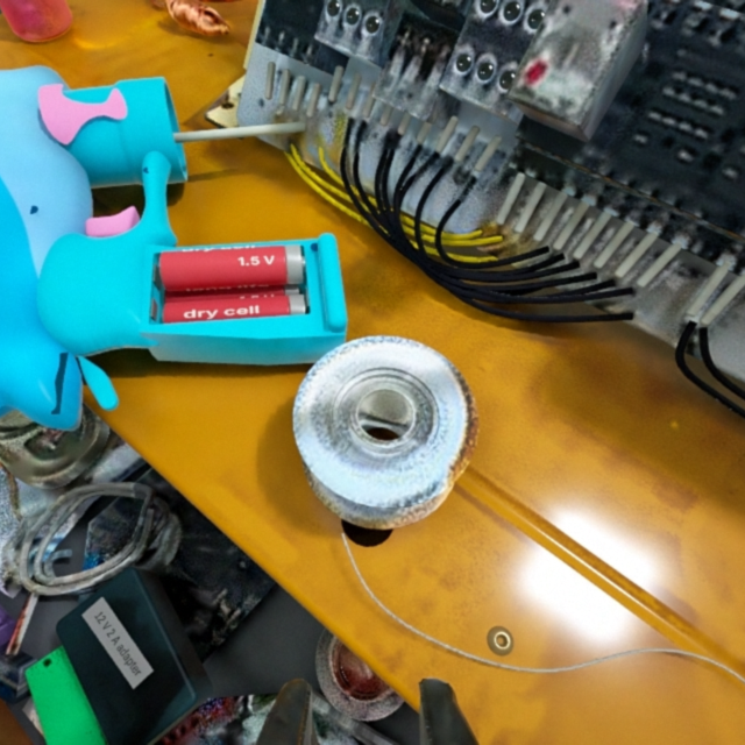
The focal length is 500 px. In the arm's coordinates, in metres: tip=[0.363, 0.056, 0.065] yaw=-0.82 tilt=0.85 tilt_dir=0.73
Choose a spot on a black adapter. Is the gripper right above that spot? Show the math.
Black adapter: pixel (133, 700)
Going straight down, the gripper lands at: (356, 664)
Error right in the image ≈ -0.098 m
Error up in the image ≈ -0.013 m
Image right, in the arm's axes = (cos(yaw), sin(yaw)) = (cos(-0.82), sin(-0.82)) = (0.682, -0.731)
Image up, in the arm's axes = (-sin(yaw), cos(yaw)) = (0.731, 0.682)
Move = error right × image right + error up × image up = -0.098 × (0.682, -0.731) + (-0.013) × (0.731, 0.682) = (-0.076, 0.063) m
New position = tip + move = (0.363, 0.056) + (-0.076, 0.063) = (0.287, 0.119) m
Distance to move = √((-0.076)² + 0.063²) = 0.099 m
Lined up (within 0.02 m)? 0.099 ≥ 0.02, so no
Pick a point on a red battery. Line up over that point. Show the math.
Red battery: pixel (270, 267)
Going straight down, the gripper lands at: (356, 664)
Error right in the image ≈ -0.030 m
Error up in the image ≈ 0.128 m
Image right, in the arm's axes = (cos(yaw), sin(yaw)) = (cos(-0.82), sin(-0.82)) = (0.682, -0.731)
Image up, in the arm's axes = (-sin(yaw), cos(yaw)) = (0.731, 0.682)
Move = error right × image right + error up × image up = -0.030 × (0.682, -0.731) + 0.128 × (0.731, 0.682) = (0.073, 0.109) m
New position = tip + move = (0.363, 0.056) + (0.073, 0.109) = (0.436, 0.165) m
Distance to move = √(0.073² + 0.109²) = 0.131 m
Lined up to begin with (within 0.02 m)? 0.131 ≥ 0.02, so no
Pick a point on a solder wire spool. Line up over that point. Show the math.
Solder wire spool: pixel (388, 367)
Going straight down, the gripper lands at: (356, 664)
Error right in the image ≈ 0.010 m
Error up in the image ≈ 0.086 m
Image right, in the arm's axes = (cos(yaw), sin(yaw)) = (cos(-0.82), sin(-0.82)) = (0.682, -0.731)
Image up, in the arm's axes = (-sin(yaw), cos(yaw)) = (0.731, 0.682)
Move = error right × image right + error up × image up = 0.010 × (0.682, -0.731) + 0.086 × (0.731, 0.682) = (0.070, 0.051) m
New position = tip + move = (0.363, 0.056) + (0.070, 0.051) = (0.433, 0.107) m
Distance to move = √(0.070² + 0.051²) = 0.087 m
Lined up to begin with (within 0.02 m)? 0.087 ≥ 0.02, so no
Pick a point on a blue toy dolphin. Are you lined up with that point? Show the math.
Blue toy dolphin: pixel (7, 215)
Going straight down, the gripper lands at: (356, 664)
Error right in the image ≈ -0.119 m
Error up in the image ≈ 0.138 m
Image right, in the arm's axes = (cos(yaw), sin(yaw)) = (cos(-0.82), sin(-0.82)) = (0.682, -0.731)
Image up, in the arm's axes = (-sin(yaw), cos(yaw)) = (0.731, 0.682)
Move = error right × image right + error up × image up = -0.119 × (0.682, -0.731) + 0.138 × (0.731, 0.682) = (0.020, 0.181) m
New position = tip + move = (0.363, 0.056) + (0.020, 0.181) = (0.383, 0.237) m
Distance to move = √(0.020² + 0.181²) = 0.182 m
Lined up (within 0.02 m)? 0.182 ≥ 0.02, so no
